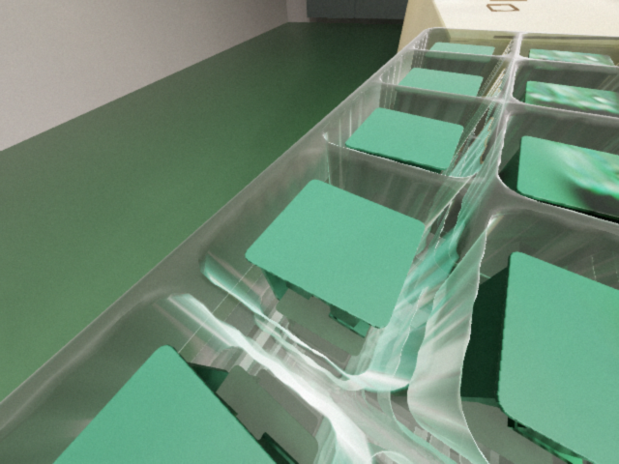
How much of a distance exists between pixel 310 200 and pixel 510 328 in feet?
0.276

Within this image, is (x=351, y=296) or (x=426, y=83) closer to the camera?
(x=351, y=296)

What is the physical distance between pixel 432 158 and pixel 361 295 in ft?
0.299

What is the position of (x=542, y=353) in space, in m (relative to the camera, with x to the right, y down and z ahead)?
(0.066, 0.035, 0.060)

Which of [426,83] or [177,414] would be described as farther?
[426,83]

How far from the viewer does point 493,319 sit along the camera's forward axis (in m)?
0.076

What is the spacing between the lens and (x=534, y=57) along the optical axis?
19.8cm

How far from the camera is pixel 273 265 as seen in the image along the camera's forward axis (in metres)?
0.082

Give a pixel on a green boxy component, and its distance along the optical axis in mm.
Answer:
[369,269], 79 mm

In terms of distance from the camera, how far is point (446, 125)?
0.136 m

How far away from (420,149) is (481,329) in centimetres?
9.4

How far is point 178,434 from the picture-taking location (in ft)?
0.179

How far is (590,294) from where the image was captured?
0.069 meters

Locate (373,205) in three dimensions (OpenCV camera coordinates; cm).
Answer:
(3.0, -1.2, 9.8)

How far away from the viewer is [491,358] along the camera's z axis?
68mm

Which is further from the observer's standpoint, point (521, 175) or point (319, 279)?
point (521, 175)

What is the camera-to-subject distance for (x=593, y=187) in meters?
0.097
